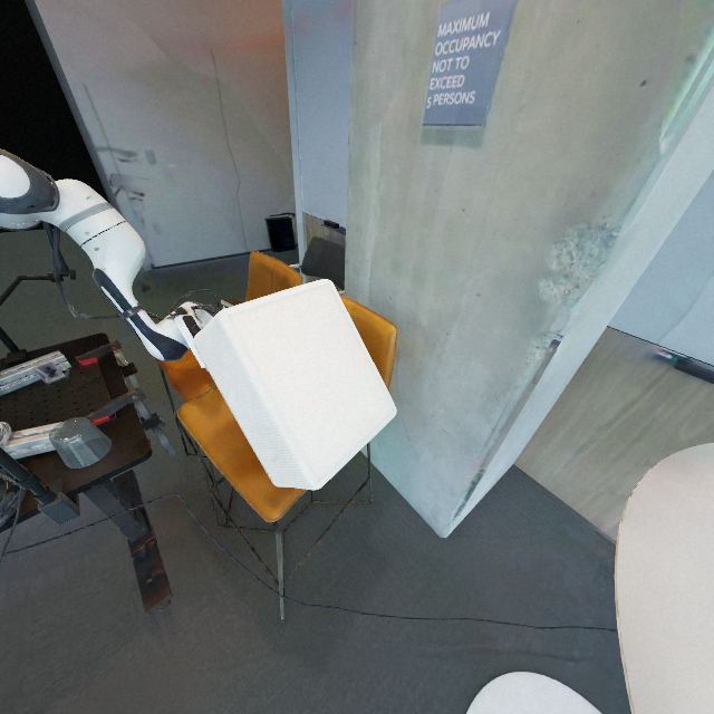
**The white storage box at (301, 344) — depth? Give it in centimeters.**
55.3 cm

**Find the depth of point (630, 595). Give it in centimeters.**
26.5 cm

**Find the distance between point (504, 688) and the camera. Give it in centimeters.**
89.9 cm

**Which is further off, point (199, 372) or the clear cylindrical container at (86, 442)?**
Point (199, 372)

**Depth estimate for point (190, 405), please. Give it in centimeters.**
81.4 cm

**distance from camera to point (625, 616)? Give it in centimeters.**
25.3 cm

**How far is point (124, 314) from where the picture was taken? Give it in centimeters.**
66.2 cm

